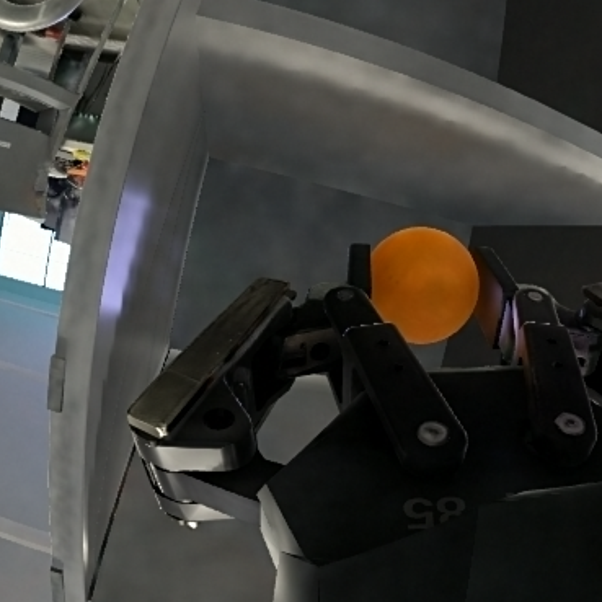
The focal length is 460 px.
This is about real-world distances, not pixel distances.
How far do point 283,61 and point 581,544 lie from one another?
0.136 m

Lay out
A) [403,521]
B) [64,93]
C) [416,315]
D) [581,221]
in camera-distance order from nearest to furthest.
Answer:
[403,521]
[416,315]
[581,221]
[64,93]

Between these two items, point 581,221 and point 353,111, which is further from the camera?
point 581,221

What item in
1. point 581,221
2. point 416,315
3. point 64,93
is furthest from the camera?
point 64,93

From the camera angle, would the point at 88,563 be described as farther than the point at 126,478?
No

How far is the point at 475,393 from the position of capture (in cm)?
9.1

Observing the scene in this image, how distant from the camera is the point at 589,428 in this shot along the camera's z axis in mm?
70

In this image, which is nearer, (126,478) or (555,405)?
(555,405)

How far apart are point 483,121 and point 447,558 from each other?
135mm

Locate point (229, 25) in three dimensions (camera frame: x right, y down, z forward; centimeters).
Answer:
(-2.1, -7.2, 10.7)

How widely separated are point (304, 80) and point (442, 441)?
11.9cm

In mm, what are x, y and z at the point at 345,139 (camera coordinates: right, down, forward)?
(20, -75, 204)

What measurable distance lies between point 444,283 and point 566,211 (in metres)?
0.144

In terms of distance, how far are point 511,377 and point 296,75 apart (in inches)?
4.34

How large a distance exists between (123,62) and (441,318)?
118 millimetres

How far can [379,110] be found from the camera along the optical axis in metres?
0.151

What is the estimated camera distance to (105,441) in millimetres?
118

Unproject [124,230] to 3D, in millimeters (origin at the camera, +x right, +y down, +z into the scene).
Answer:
(-40, -15, 98)

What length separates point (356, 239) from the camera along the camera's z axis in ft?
1.237

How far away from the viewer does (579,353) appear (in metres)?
0.116

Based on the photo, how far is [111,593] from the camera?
103mm

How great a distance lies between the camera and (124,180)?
0.086m

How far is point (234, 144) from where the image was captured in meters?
0.274
